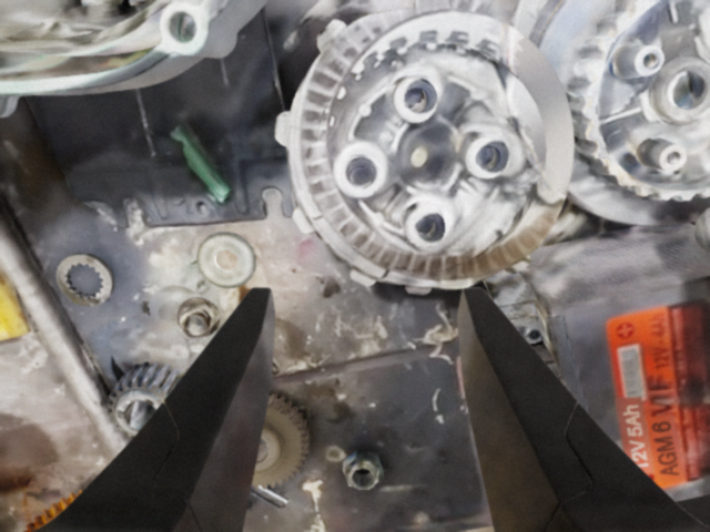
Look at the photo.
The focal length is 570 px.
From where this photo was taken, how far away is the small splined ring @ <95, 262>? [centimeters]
27.9

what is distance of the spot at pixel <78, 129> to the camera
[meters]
0.249

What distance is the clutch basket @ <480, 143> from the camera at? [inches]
8.7

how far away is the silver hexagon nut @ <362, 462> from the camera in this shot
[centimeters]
31.1

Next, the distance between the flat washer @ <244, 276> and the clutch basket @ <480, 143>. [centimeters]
13.0

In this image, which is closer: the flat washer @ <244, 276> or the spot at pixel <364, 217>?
spot at pixel <364, 217>

